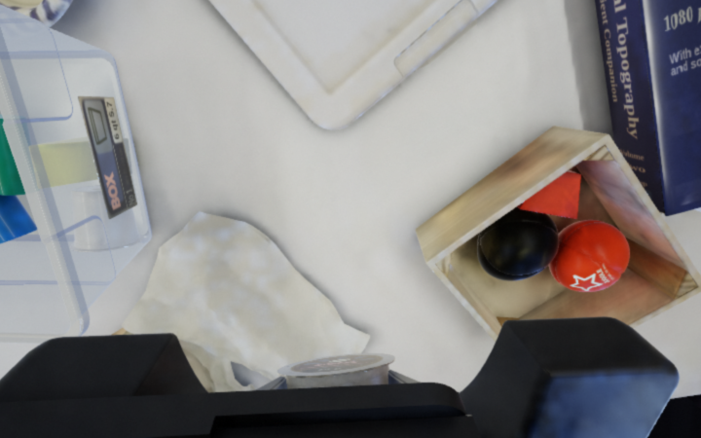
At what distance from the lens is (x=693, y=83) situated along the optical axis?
20.2cm

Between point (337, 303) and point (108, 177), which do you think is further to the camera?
point (337, 303)

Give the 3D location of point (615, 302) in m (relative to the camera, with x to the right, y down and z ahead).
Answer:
(0.199, 0.063, 0.257)

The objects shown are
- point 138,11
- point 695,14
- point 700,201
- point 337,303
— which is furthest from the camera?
point 337,303

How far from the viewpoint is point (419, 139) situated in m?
0.267

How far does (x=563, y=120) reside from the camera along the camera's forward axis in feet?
0.839

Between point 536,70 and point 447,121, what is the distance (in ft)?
0.229

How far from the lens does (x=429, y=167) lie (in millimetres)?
274

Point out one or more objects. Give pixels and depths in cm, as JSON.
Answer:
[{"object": "red juggling ball", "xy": [586, 258], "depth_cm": 23.8}]

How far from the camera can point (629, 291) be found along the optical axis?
25.6 centimetres

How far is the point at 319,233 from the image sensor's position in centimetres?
29.8

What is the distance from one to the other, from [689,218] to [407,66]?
0.258 m

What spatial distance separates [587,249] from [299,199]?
21.8 cm

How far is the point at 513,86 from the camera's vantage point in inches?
9.84

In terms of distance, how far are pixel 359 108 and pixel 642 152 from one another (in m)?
0.194

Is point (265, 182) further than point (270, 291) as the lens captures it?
No

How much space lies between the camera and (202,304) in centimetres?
30.2

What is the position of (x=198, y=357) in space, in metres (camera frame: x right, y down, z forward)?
(-0.151, 0.137, 0.336)
